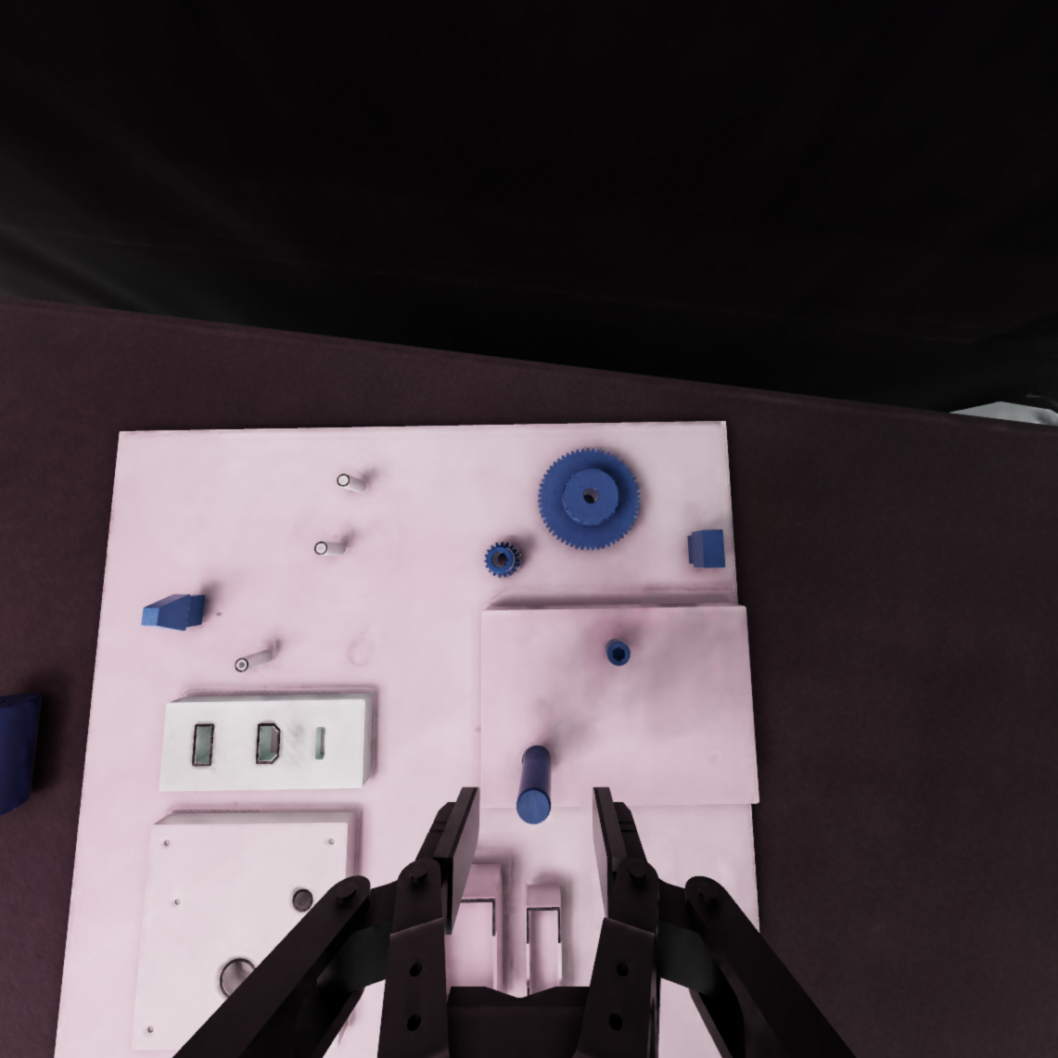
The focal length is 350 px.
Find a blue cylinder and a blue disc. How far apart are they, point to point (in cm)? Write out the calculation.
Blue cylinder: pixel (536, 793), depth ≈ 15.4 cm
Blue disc: pixel (611, 494), depth ≈ 19.6 cm
Difference in the image plane ≈ 14.1 cm
Depth difference = 19.6 − 15.4 = 4.2 cm
Total distance = √(difference in the image plane² + depth difference²) = √(14.1² + 4.2²) = 14.7 cm
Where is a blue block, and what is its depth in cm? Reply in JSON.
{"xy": [174, 618], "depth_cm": 19.3}
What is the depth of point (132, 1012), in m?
0.190
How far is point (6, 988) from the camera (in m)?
0.197
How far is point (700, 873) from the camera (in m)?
0.196
